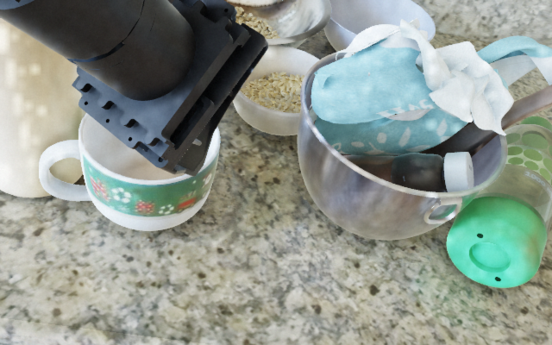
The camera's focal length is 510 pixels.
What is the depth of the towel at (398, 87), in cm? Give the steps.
Physical size ≈ 16.5 cm
Edges: (312, 87), (508, 87)
Size in the image = 508 - 312 = 196 px
Depth = focal length · physical size / size in the image = 510 · 16.5 / 196 = 42.9 cm
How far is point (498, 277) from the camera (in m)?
0.488
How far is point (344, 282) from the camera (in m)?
0.484
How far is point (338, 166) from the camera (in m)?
0.428
